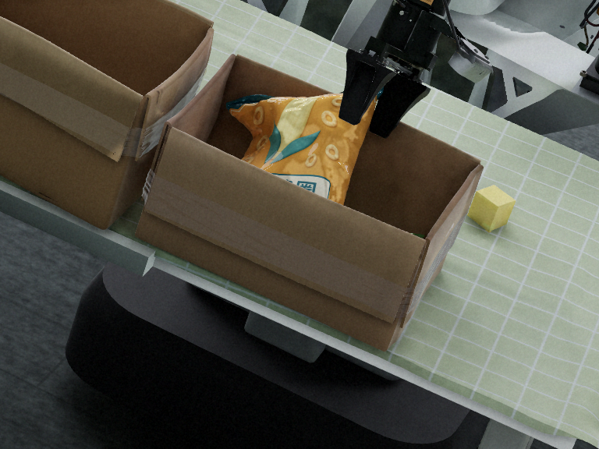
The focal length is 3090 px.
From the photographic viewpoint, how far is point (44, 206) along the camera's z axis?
10.889ft

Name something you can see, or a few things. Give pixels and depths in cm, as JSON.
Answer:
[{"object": "yellow cube block", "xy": [493, 208], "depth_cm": 353.5}]

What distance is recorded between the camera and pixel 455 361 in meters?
3.299

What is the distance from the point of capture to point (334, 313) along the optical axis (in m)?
3.271

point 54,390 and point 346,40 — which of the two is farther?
point 54,390

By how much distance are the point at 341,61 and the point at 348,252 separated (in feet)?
1.984

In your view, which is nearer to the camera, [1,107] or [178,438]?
[1,107]

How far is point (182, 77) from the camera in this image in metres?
3.282

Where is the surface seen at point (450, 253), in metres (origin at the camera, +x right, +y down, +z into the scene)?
(0.170, 0.033, 3.480)

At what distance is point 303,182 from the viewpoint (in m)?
3.282

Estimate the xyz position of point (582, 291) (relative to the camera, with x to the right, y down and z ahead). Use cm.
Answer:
(32.0, 7.6, 349.4)

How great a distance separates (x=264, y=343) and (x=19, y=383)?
1.178 feet

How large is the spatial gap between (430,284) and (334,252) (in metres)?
0.216

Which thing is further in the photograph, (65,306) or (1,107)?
(65,306)

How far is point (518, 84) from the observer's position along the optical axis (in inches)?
154.22

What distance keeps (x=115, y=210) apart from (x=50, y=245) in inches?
53.33

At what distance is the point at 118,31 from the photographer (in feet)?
11.197

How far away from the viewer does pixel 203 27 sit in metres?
3.375
